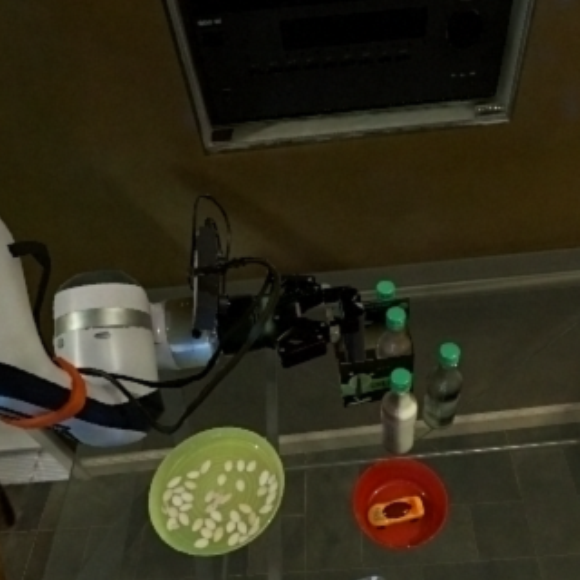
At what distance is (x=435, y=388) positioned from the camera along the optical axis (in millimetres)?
665

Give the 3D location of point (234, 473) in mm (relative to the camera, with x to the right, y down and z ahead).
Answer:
(-77, 267, 727)

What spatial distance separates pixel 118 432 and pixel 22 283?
0.626 feet

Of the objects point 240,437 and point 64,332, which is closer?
point 64,332

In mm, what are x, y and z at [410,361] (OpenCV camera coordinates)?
(172, 106, 718)

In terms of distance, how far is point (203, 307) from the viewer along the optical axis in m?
0.555

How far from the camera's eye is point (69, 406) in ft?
1.428

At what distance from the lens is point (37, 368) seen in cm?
40.5

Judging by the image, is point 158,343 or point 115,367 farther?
point 158,343

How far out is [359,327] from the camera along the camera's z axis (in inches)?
25.74

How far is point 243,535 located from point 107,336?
0.323 m

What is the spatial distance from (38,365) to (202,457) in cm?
40.0

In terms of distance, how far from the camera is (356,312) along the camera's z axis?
641 mm

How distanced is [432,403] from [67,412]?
1.498 ft

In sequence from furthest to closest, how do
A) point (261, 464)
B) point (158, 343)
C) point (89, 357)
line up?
point (261, 464) > point (158, 343) > point (89, 357)

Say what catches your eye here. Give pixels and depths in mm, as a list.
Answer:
- green plate [198,450]: 763 mm
- bottle [397,441]: 685 mm
- red bowl [394,479]: 682 mm

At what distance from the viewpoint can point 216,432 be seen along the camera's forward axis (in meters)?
0.767

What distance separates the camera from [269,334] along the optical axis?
0.635 m
